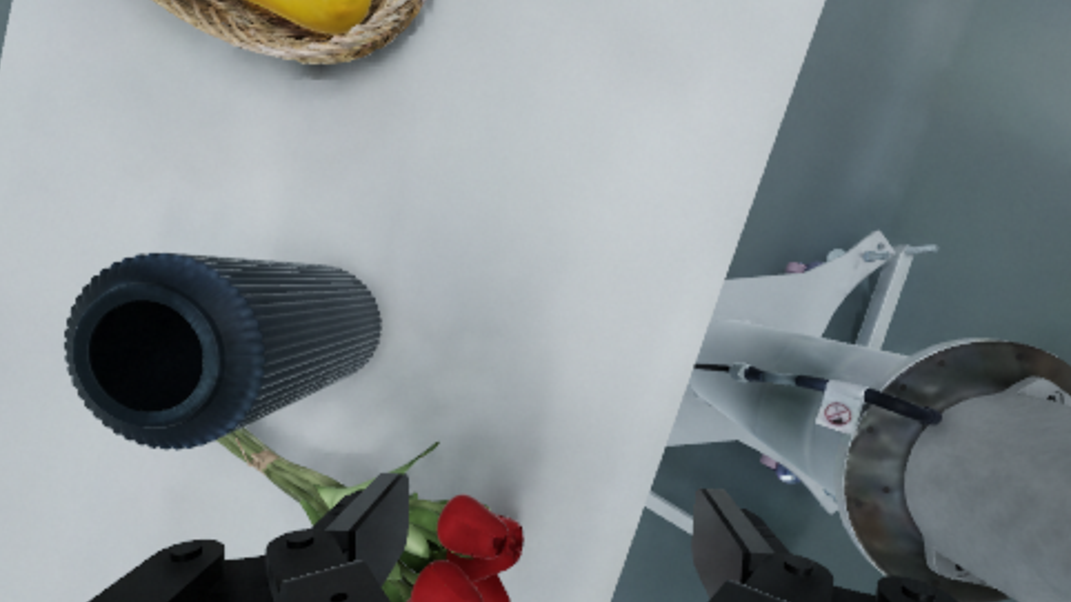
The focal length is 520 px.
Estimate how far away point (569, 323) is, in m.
0.430
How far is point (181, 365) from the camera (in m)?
0.316
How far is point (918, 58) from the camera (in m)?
1.128
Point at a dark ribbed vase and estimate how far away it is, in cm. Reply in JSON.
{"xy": [272, 320], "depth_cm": 25.8}
